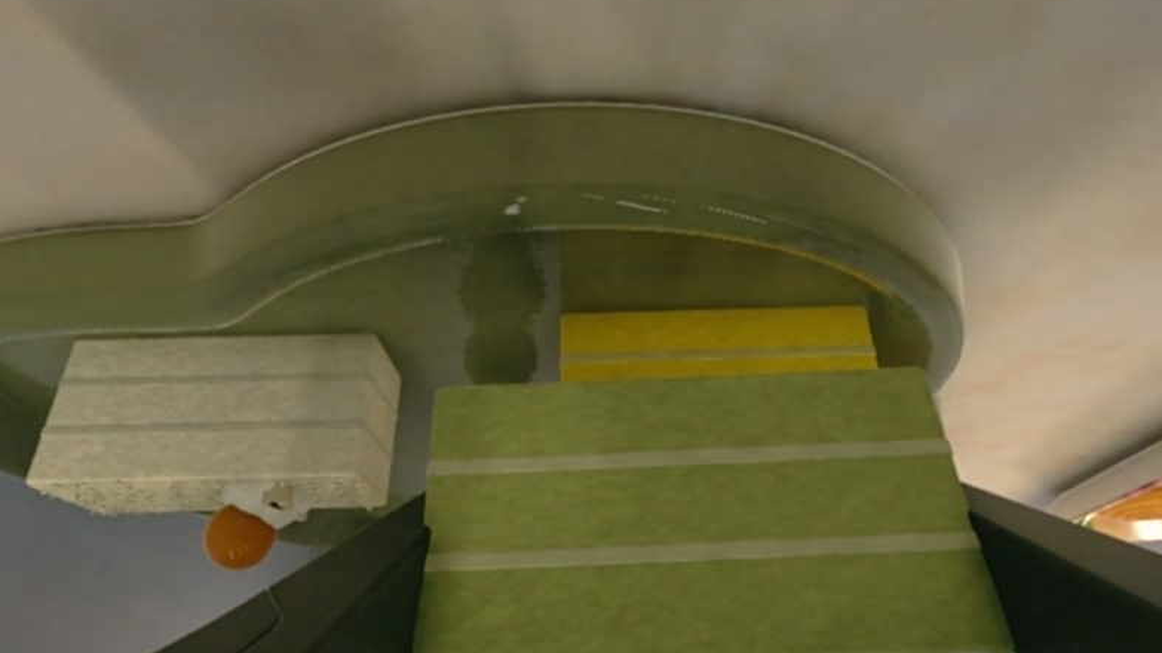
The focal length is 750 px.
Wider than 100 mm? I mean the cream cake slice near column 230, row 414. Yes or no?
No.

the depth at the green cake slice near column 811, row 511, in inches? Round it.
3 in.

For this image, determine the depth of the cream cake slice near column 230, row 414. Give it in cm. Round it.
15 cm.

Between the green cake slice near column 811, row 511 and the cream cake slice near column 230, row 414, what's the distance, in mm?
120 mm.

